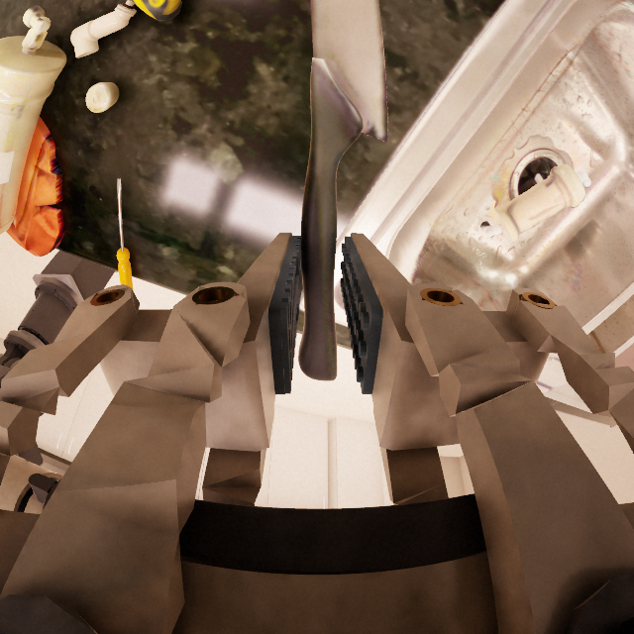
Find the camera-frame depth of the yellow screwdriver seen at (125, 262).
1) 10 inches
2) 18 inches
1
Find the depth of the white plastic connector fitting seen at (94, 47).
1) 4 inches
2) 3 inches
1
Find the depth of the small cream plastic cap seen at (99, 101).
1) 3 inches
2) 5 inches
2
